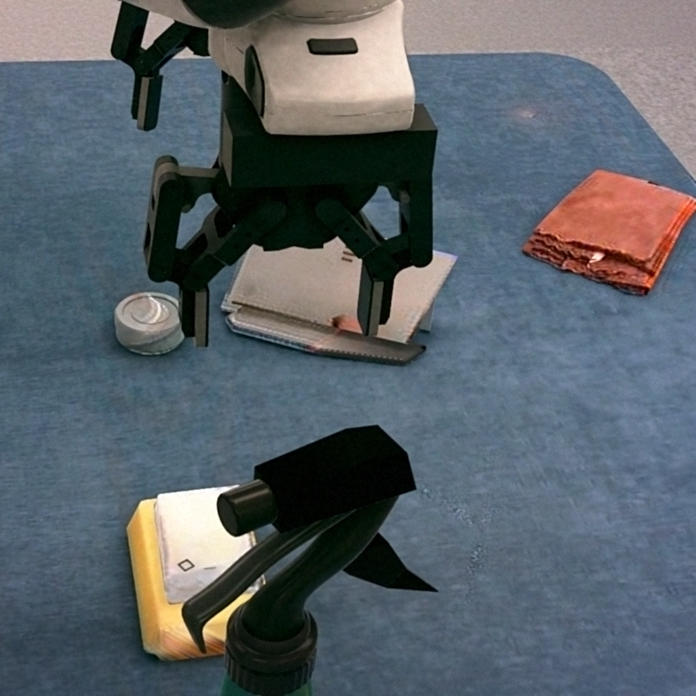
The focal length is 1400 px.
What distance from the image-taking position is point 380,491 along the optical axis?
1.537ft

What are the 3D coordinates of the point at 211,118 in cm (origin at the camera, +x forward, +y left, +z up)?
(134.4, 13.1, 22.0)

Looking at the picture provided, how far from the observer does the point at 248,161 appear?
596 mm

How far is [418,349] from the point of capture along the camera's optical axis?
106.4 cm

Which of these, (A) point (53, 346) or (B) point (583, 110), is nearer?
(A) point (53, 346)

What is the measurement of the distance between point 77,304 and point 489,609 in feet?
1.364

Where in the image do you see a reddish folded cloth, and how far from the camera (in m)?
[621,231], 1.214 m

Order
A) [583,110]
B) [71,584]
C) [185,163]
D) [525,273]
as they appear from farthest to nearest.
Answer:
[583,110]
[185,163]
[525,273]
[71,584]

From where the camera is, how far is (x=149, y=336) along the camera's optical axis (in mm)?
1025

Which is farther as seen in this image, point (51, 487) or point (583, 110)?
point (583, 110)

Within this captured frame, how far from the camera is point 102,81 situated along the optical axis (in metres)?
1.386

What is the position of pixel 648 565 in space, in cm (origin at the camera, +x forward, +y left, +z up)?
(90.5, -19.4, -14.0)

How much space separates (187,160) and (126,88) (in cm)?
15.2

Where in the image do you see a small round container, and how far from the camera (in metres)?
(140,319), 1.036 metres

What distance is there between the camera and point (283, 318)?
1.079m

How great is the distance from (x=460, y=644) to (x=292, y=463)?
41.9 cm

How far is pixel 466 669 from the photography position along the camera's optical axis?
32.34 inches

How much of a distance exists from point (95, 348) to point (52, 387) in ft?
0.178

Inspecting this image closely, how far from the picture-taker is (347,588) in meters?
0.865
